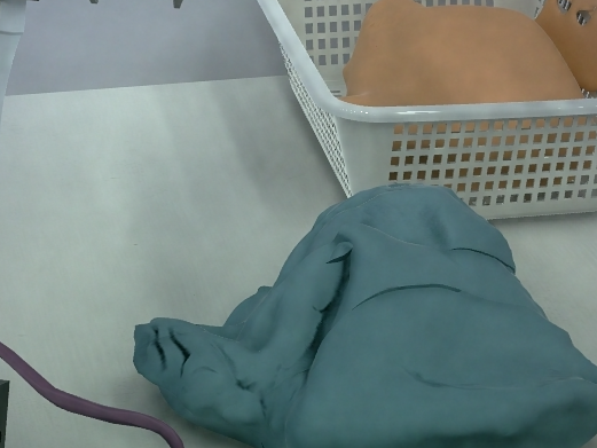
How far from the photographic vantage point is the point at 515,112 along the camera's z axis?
5.169 ft

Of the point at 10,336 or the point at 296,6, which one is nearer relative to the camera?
the point at 10,336

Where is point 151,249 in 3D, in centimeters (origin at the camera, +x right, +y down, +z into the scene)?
(-10.5, 1.8, 161.0)

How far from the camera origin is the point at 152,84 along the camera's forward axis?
1.921 m

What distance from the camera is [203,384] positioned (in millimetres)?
1345

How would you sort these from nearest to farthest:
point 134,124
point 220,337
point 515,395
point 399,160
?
point 515,395, point 220,337, point 399,160, point 134,124

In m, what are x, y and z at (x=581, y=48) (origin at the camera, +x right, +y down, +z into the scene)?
(0.220, -0.137, 1.751)

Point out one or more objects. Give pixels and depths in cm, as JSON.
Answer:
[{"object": "white laundry basket", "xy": [345, 131], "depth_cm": 159.3}]

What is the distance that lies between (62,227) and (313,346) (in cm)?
33.4

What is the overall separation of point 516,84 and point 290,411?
46.6 centimetres

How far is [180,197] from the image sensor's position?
5.535 feet

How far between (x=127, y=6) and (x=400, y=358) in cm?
65.2

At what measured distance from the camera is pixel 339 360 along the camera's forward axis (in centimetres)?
132.2

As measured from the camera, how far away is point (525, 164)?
5.327ft

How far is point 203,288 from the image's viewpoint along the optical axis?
1.557 m

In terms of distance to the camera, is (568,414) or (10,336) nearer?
(568,414)

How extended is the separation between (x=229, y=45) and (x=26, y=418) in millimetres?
602

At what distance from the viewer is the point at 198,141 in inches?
70.07
